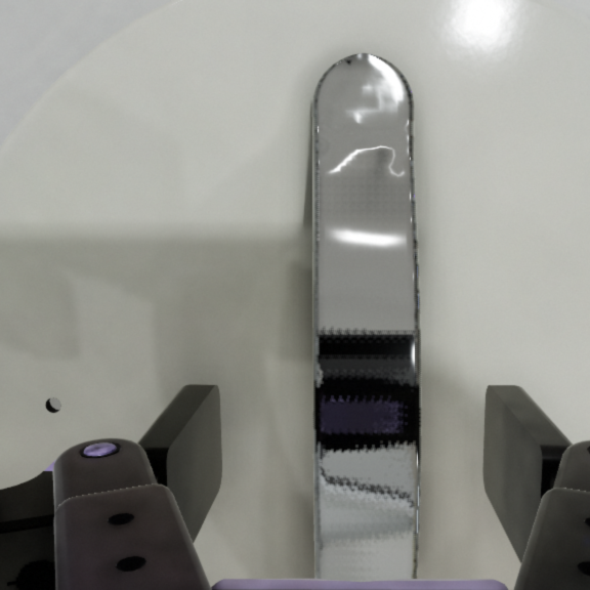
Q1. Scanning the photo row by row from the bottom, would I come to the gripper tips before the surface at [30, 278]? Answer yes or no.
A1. Yes.

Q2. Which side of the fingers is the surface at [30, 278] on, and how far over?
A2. Left by 7.6 cm.

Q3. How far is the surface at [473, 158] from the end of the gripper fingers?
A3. About 6.7 cm.

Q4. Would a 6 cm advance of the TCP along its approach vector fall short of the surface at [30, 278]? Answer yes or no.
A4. No.

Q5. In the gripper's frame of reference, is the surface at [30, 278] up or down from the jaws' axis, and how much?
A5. Up by 2.6 cm.

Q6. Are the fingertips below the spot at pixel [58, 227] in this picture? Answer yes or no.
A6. Yes.

